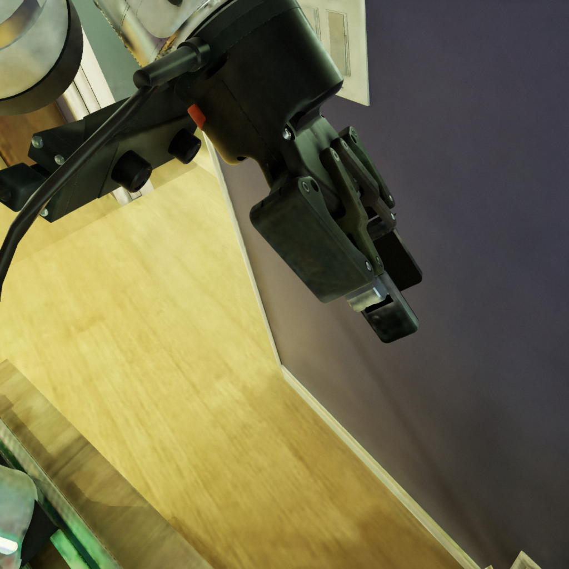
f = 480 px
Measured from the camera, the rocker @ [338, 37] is 52.8 centimeters away.
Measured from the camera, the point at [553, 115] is 38.5 centimeters away.
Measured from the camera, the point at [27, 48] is 24.2 centimeters away.
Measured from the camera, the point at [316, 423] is 152.9 centimeters away.
